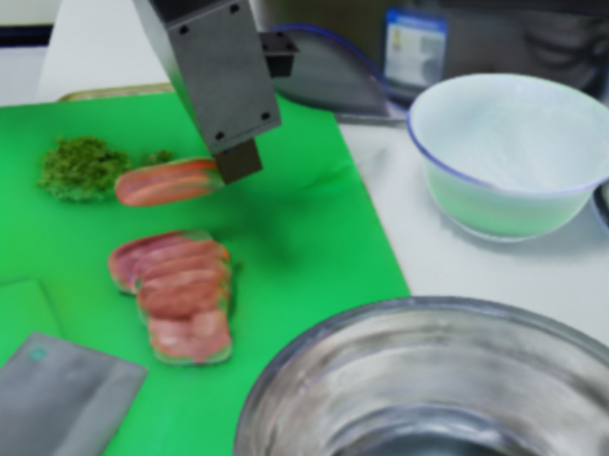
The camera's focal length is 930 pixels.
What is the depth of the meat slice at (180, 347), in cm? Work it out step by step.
True size ≈ 4.8 cm
Endpoints: (153, 349), (231, 345)
Size in pixels = √((231 - 153)² + (349 - 345)²) = 78 px
Depth = focal length · true size / size in pixels = 930 · 4.8 / 78 = 57.2 cm
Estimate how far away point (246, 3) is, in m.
0.456
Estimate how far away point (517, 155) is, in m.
0.717
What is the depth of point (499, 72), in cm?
74.1
